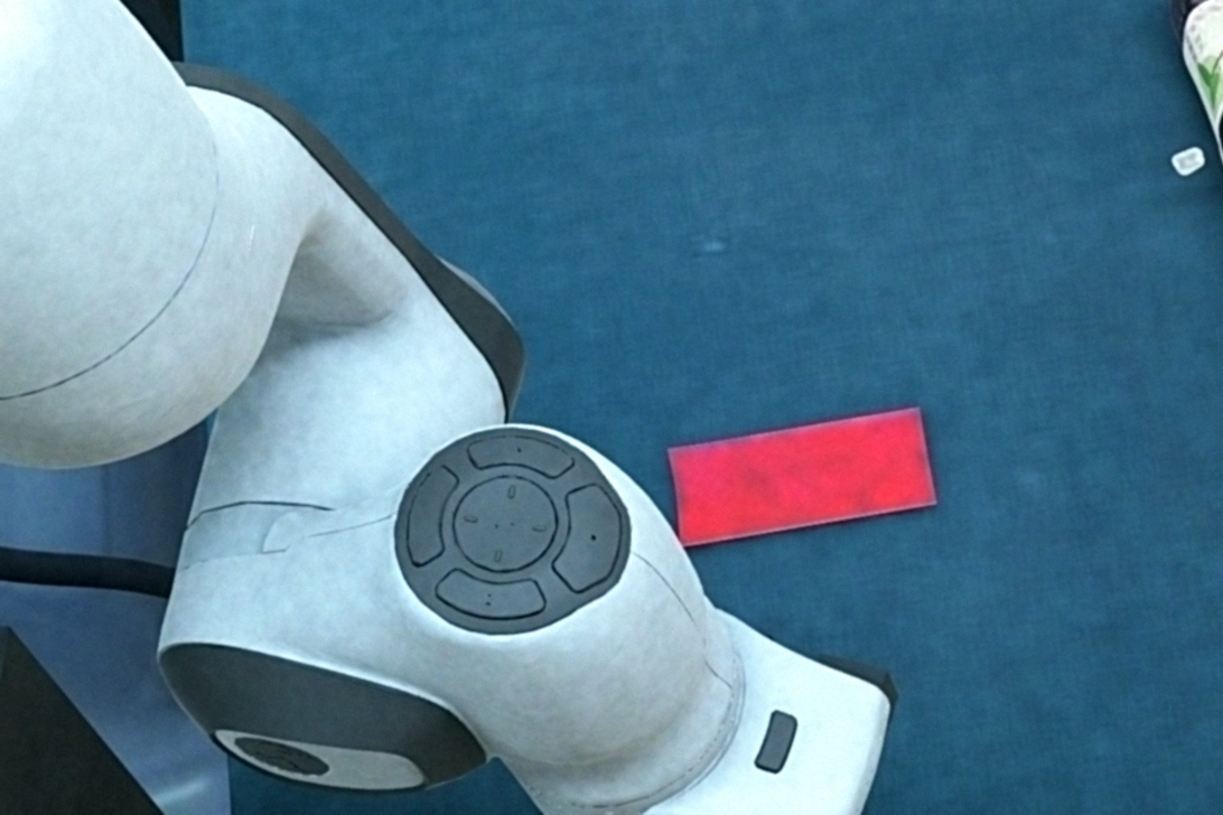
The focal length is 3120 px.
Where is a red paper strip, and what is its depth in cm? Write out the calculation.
Position in the image: (808, 480)
Opposite edges: (677, 497), (927, 456)
Size in the image = √((927 - 677)² + (497 - 456)²) = 253 px
Real size ≈ 10.8 cm
Depth = focal length · real size / size in the image = 3120 · 10.8 / 253 = 133.2 cm
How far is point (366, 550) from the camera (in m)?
0.96
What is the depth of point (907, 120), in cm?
141.2
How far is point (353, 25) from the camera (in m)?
1.46
